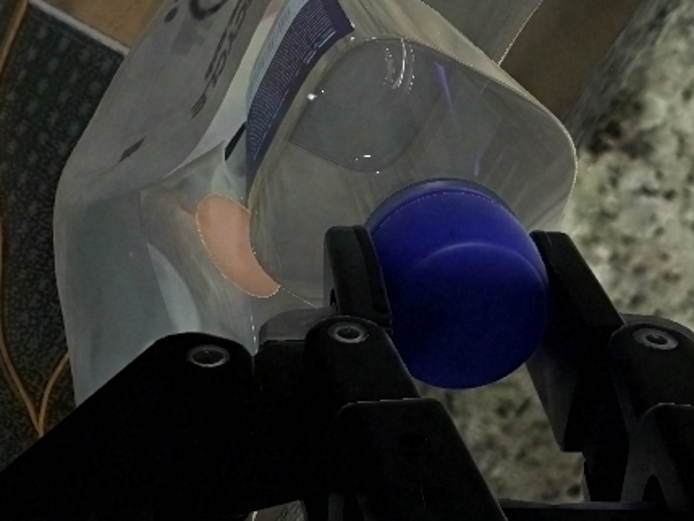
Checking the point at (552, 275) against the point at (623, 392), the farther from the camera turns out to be the point at (552, 275).
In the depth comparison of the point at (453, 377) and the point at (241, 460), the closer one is the point at (241, 460).
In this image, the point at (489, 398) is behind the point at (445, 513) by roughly 16 centimeters.
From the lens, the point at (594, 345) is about 14 centimeters away.
